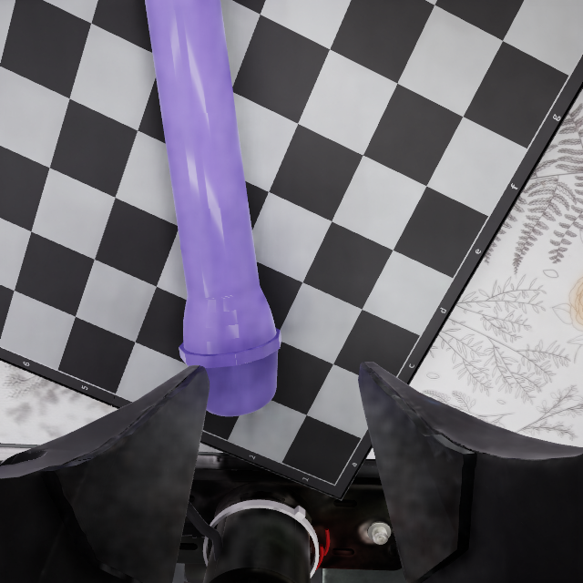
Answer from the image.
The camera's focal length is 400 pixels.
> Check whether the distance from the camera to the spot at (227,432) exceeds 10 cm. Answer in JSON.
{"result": true}
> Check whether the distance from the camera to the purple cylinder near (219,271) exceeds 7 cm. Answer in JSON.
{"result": true}
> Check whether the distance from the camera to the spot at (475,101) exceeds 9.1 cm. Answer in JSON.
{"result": true}
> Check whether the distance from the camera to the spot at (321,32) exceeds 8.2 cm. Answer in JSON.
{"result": true}
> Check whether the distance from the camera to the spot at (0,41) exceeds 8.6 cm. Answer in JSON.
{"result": true}
